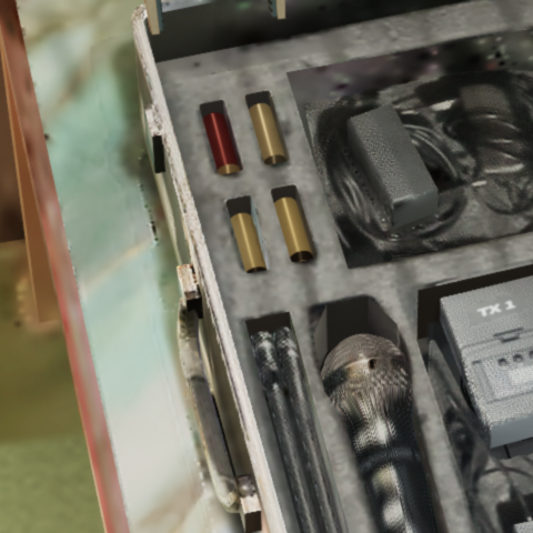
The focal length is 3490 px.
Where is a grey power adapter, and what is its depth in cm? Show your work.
Pixel: (408, 192)
Edges: (365, 113), (420, 218)
Size in pixels = √((420 − 365)² + (218 − 113)²) = 119 px
True size ≈ 7.2 cm
Depth = focal length × true size ÷ size in pixels = 3490 × 7.2 ÷ 119 = 211.2 cm
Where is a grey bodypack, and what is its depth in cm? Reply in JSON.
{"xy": [529, 390], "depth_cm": 190.3}
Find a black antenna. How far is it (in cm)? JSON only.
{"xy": [265, 371], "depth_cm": 192.0}
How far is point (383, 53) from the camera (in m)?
2.034
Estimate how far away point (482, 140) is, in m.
2.017
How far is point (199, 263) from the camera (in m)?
1.902
